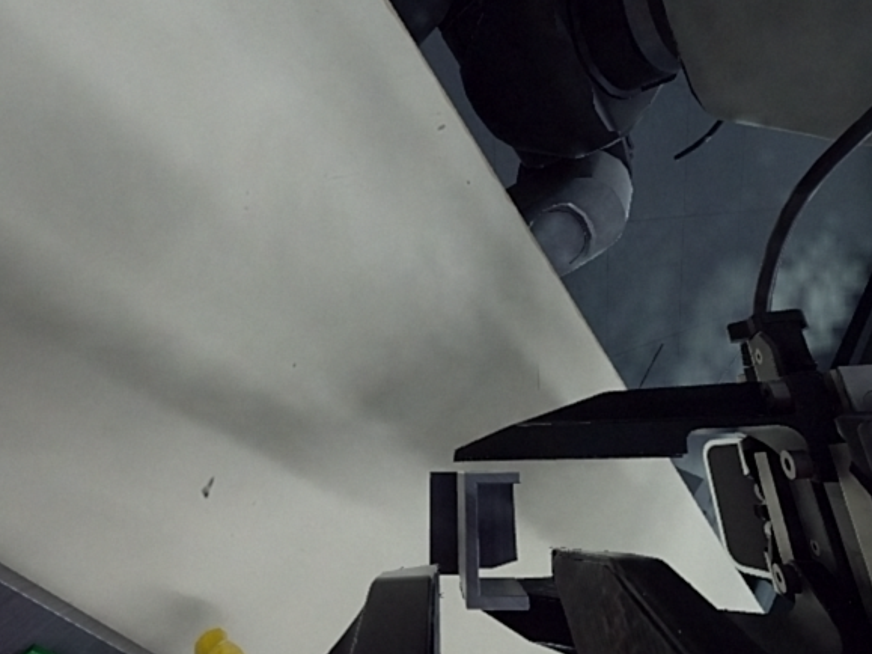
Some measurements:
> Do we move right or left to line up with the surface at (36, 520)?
left
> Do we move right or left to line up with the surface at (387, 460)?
left
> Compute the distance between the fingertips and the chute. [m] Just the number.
0.013
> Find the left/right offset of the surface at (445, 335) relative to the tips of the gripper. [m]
left by 0.006
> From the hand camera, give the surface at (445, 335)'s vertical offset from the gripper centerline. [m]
up by 0.049
